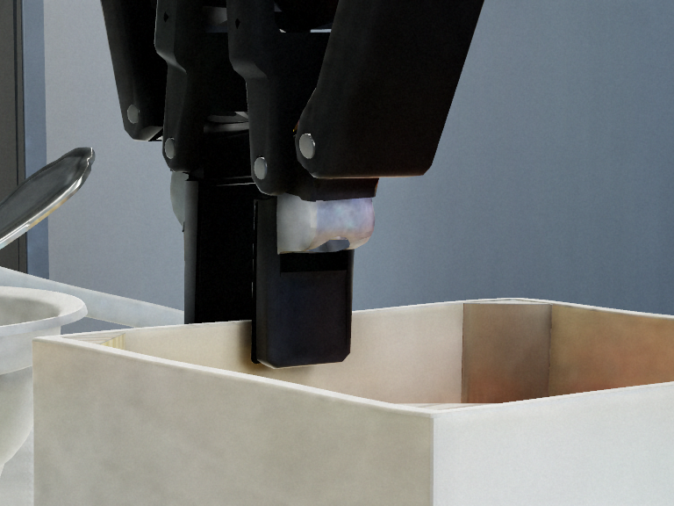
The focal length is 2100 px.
**Question:** Determine whether the surface at column 619, row 500 or the metal spoon at column 52, row 196 is closer to the camera.
**Answer:** the surface at column 619, row 500

**Question:** Determine whether the surface at column 171, row 162 or the surface at column 201, row 481 is closer to the camera.
**Answer:** the surface at column 201, row 481

**Question:** Determine whether the surface at column 28, row 337 or the surface at column 0, row 209 is closer to the camera.
**Answer:** the surface at column 0, row 209

